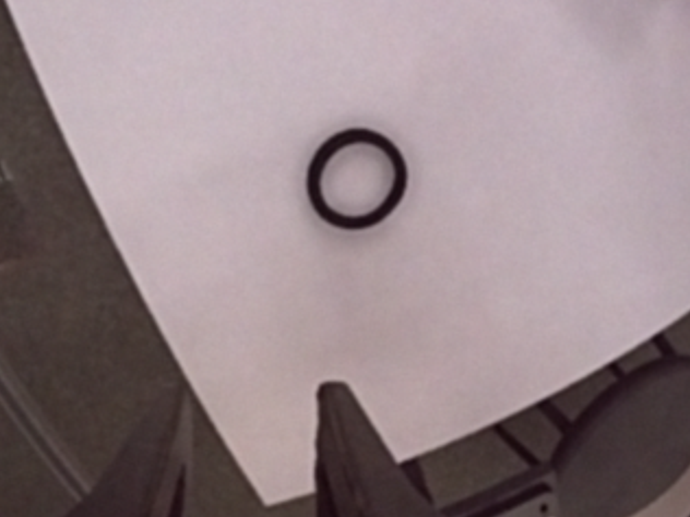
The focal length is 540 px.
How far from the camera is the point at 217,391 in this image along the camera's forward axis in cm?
28.1

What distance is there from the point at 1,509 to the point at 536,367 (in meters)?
1.40

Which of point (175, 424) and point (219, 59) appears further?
point (219, 59)

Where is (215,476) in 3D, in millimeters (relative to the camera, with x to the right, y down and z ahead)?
(-268, 495, 1108)

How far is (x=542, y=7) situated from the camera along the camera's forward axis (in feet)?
0.76

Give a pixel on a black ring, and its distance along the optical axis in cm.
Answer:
[400, 182], 24.3 cm

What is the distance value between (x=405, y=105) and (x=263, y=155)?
70mm

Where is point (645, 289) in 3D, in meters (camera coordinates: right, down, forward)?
(0.189, 0.026, 0.303)

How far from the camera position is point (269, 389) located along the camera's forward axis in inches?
11.20

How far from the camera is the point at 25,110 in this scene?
76.9 cm

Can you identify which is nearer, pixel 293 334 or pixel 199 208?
pixel 199 208

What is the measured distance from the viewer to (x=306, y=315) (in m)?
0.27

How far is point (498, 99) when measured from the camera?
24.6 cm

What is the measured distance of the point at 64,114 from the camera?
21.6cm

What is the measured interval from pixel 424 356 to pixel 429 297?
0.04 meters

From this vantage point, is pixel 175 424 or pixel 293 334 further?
pixel 293 334

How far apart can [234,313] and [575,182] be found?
190 millimetres

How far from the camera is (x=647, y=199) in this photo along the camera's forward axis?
0.920 feet
